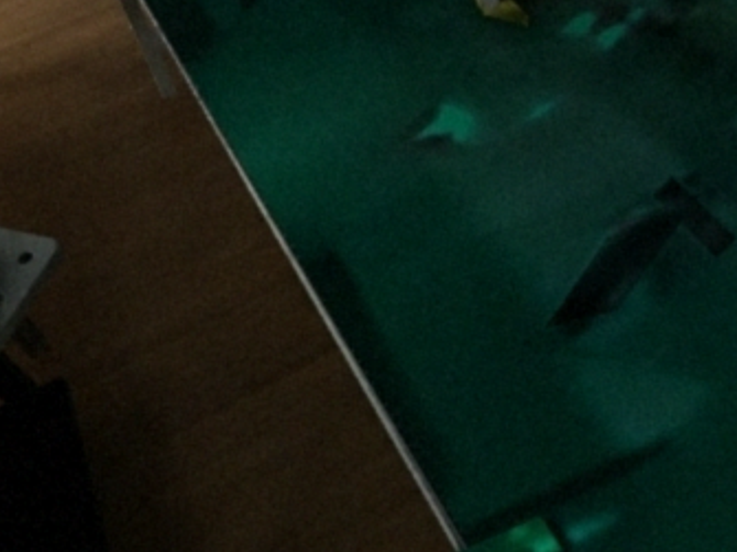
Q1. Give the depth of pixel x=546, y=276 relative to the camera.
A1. 57.3 cm

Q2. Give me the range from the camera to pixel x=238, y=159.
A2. 68.6 cm

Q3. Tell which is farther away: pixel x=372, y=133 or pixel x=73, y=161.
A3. pixel x=73, y=161

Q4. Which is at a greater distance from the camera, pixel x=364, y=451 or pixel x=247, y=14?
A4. pixel x=364, y=451

